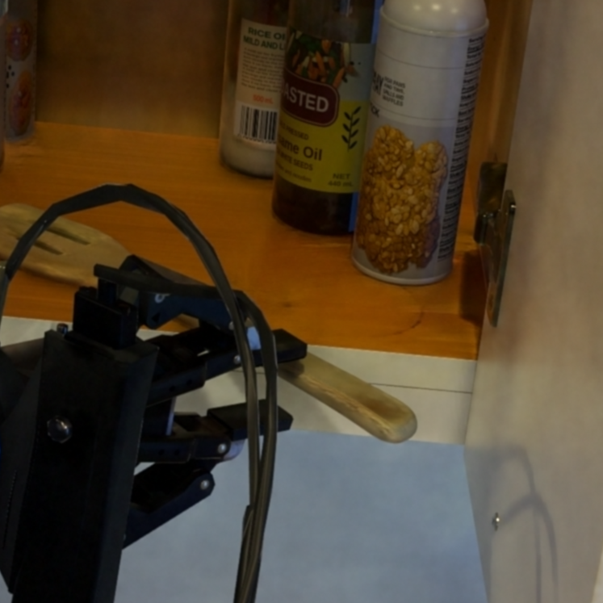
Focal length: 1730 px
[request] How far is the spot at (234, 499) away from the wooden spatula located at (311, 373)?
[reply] ~461 mm
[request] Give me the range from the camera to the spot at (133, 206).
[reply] I'd estimate 1002 mm.
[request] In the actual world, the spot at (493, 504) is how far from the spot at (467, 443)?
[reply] Estimated: 96 mm.
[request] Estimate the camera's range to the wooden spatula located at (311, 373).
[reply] Close to 823 mm.
